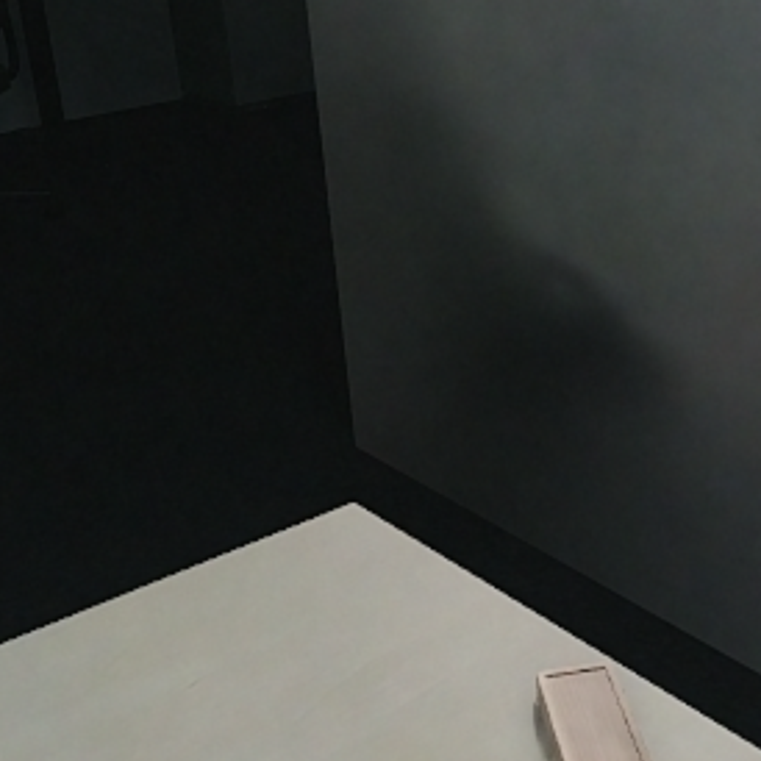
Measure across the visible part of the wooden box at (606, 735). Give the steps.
Actual size ~ 4.9 cm
Edges: (554, 752), (638, 726)
Size in pixels = sqrt((638 - 554)**2 + (752 - 726)**2) = 88 px
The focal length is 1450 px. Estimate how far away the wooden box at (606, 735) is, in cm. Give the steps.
Distance = focal length * actual size / size in pixels = 1450 * 4.9 / 88 = 80.7 cm
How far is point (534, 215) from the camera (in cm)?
222.4
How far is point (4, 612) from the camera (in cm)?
238.3
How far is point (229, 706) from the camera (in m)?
0.875
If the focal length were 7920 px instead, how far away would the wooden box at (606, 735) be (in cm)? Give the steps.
Distance = focal length * actual size / size in pixels = 7920 * 4.9 / 88 = 441.0 cm
